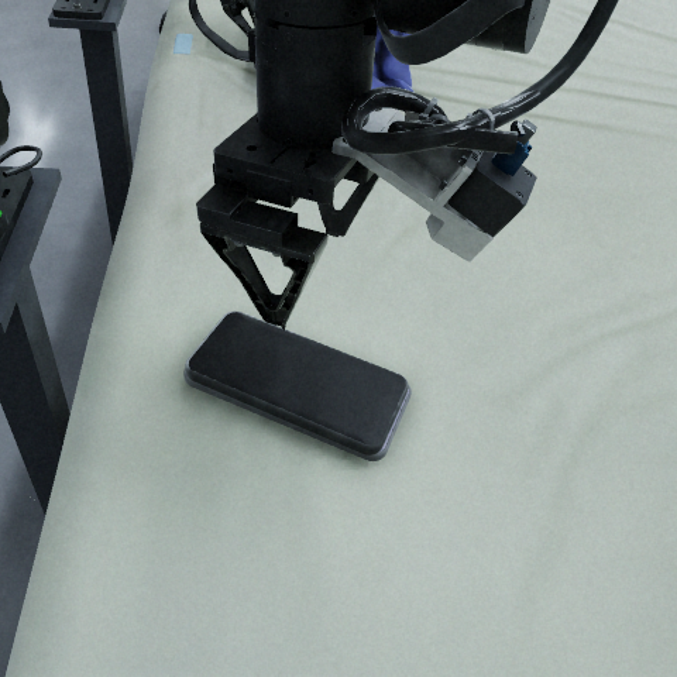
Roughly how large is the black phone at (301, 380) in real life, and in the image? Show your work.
Physical span ≈ 15.6 cm
Endpoints: (204, 338), (394, 420)
Apparent span = √((394 − 204)² + (420 − 338)²) = 207 px
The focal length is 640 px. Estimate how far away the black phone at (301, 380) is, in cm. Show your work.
Distance from the camera = focal length × physical span ÷ apparent span = 640 × 15.6 ÷ 207 = 48.2 cm
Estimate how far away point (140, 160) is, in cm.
72.1
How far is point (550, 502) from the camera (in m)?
0.432
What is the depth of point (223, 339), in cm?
48.7
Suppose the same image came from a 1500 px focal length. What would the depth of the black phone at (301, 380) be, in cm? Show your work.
Distance from the camera = focal length × physical span ÷ apparent span = 1500 × 15.6 ÷ 207 = 113.0 cm
